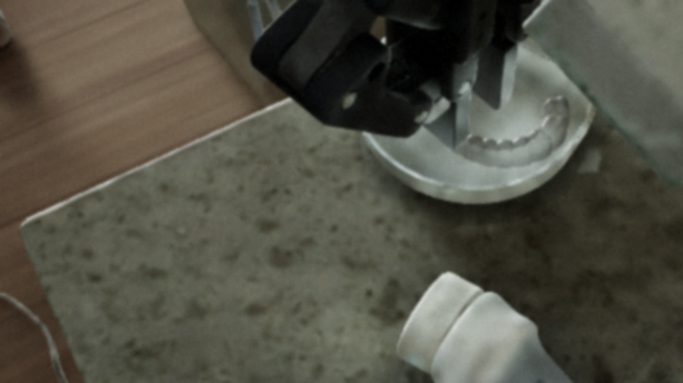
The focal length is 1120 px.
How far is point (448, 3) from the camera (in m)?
0.284
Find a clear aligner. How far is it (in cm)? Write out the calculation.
Location: (523, 149)
Endpoints: (471, 161), (570, 119)
Size in pixels = √((570 - 471)² + (161 - 119)²) = 108 px
Physical size ≈ 3.8 cm
Depth = focal length · physical size / size in pixels = 1120 · 3.8 / 108 = 39.4 cm
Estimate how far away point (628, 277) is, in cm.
36.9
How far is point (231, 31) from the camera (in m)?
1.288
